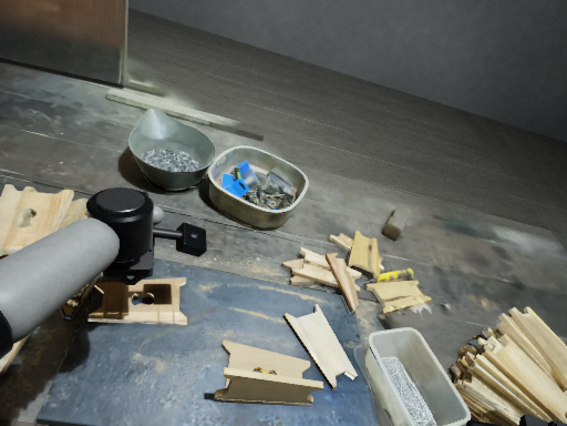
<question>Q: distance between the plastic nail tub at [405, 343] and the tan keyhole panel at [115, 310], in inches? Format: JSON</question>
<answer>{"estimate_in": 21.5}</answer>
<question>Please report the distance between the lens and the tan keyhole panel at [115, 310]. Use inches. Format: JSON</question>
<answer>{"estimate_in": 25.6}</answer>
<question>Tell me if the plastic nail tub at [405, 343] is beyond 70 in from the camera. Format: JSON</question>
<answer>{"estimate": false}</answer>
<question>So how far is point [313, 315] from point [394, 74], in inches? Format: JSON</question>
<answer>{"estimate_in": 67.8}</answer>
<question>Who is nearer to the camera, point [313, 315] or point [181, 16]? Format: JSON</question>
<answer>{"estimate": "point [313, 315]"}</answer>
<question>How far is point [66, 194] from where the picture was taken, in inches? Format: JSON</question>
<answer>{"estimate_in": 25.2}</answer>
